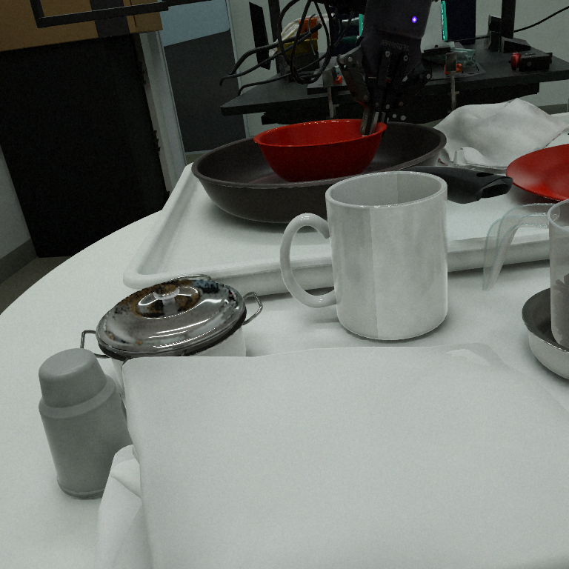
depth from camera for the domed lid at (142,318)
Options: 14.3 inches | 39.8 inches | 23.8 inches
Answer:
14.3 inches
Which object, the white mug at (395,231) or point (130,476), has more distance to the camera?
Options: point (130,476) | the white mug at (395,231)
Answer:
the white mug at (395,231)
Estimate depth: point (430,416).
Options: 15.5 inches | 8.6 inches | 27.7 inches
Answer:
8.6 inches
Which is the more faraway one, point (40,481) or point (205,479)?
Options: point (205,479) | point (40,481)
Answer:
point (40,481)
What depth would a depth sensor at the camera report for point (531,504)?
Options: 4.4 inches | 6.9 inches | 10.8 inches
Answer:
6.9 inches
